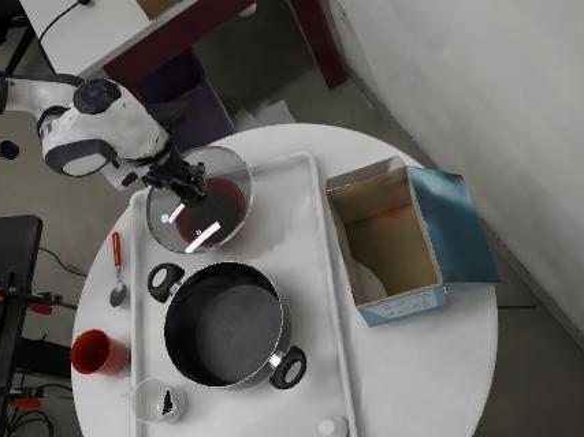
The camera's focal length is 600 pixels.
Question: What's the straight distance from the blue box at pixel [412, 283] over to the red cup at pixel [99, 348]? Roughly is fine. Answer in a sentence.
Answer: The real-world distance between the blue box at pixel [412, 283] and the red cup at pixel [99, 348] is approximately 2 ft.

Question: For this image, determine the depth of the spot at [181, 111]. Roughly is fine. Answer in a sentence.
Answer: Along the camera's viewing axis, the spot at [181, 111] is 4 ft out.

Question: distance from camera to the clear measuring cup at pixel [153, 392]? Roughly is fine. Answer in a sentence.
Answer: The photo places the clear measuring cup at pixel [153, 392] at a depth of 4 ft.

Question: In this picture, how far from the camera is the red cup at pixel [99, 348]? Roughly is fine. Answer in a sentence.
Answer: In camera coordinates, the red cup at pixel [99, 348] has a depth of 4 ft.

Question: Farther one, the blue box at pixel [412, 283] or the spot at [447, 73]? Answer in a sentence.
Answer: Of the pair the blue box at pixel [412, 283] and the spot at [447, 73], the one farther out is the spot at [447, 73].

